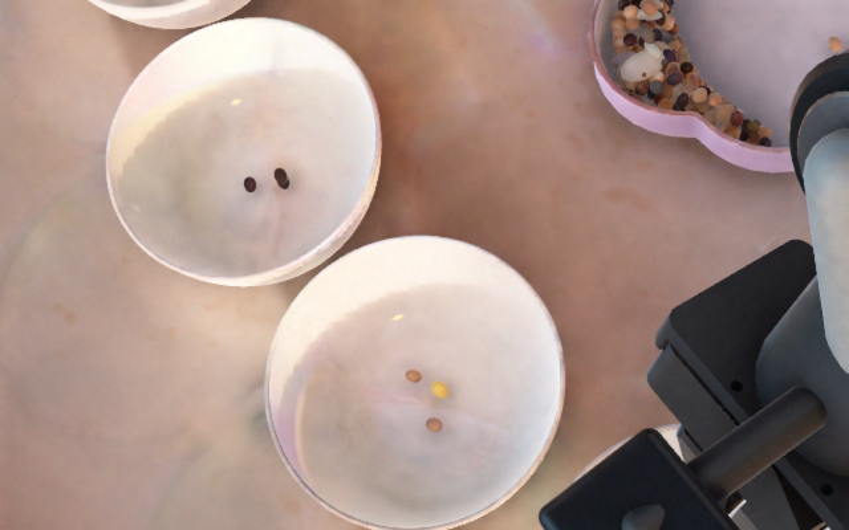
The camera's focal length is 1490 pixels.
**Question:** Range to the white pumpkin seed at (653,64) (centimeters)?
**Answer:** 63.6 cm.

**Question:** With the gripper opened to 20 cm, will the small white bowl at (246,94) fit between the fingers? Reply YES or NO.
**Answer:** YES.

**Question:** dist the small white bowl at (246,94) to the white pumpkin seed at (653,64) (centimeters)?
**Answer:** 18.3 cm.

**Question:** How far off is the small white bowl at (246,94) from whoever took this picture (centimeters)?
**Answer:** 67.4 cm.

